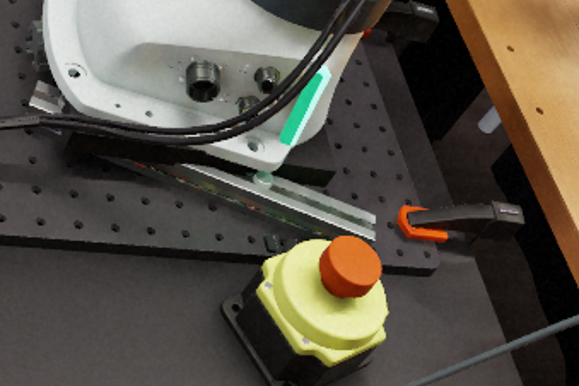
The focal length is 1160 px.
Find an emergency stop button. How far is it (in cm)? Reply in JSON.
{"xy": [321, 291], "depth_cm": 75.3}
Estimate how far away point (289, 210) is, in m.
0.83
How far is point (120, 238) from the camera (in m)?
0.77
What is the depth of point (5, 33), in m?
0.84
